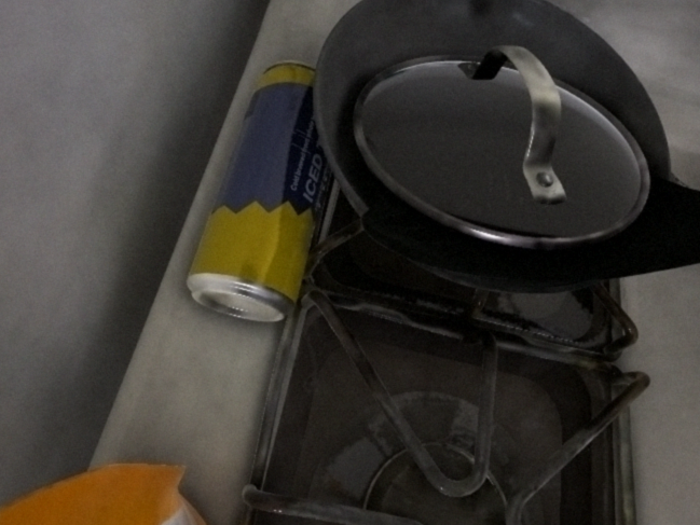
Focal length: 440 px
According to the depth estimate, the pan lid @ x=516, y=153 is 0.22 meters from the camera.
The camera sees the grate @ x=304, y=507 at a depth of 0.19 meters.
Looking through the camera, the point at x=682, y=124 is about 0.37 meters away.
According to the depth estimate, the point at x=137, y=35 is 0.23 meters from the camera.
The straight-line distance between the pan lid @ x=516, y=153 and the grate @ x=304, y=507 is 0.20 meters.
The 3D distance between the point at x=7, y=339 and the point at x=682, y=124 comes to 0.50 meters.
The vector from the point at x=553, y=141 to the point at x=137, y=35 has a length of 0.21 meters.
